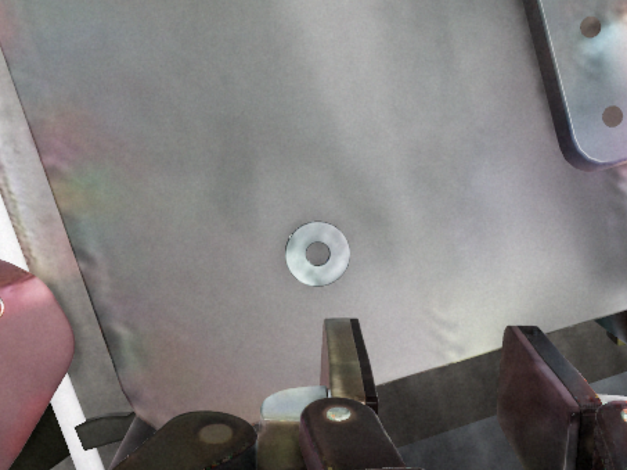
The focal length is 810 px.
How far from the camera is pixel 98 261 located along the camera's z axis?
0.235m

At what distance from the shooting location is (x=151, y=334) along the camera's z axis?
0.238 meters

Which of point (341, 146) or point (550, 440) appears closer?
point (550, 440)

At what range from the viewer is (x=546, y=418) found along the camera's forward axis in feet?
0.477

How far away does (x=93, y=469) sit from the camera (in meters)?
1.069

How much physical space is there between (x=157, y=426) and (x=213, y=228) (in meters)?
0.060

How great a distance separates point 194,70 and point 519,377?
12.7cm

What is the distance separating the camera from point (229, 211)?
23.5 centimetres

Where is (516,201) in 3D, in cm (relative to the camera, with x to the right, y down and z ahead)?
(6.0, -1.0, 24.0)

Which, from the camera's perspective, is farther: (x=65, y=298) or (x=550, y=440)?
(x=65, y=298)

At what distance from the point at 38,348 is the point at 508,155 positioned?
85.2cm

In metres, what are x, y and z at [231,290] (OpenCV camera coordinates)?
(-0.024, 0.016, 0.238)

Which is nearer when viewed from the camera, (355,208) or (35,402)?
(355,208)

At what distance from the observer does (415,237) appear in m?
0.239

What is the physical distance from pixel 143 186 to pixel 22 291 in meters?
0.813

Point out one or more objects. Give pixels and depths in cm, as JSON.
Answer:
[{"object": "washer", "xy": [332, 243], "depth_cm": 23.5}]

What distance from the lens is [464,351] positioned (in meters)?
0.243

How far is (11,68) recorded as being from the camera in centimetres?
22.8
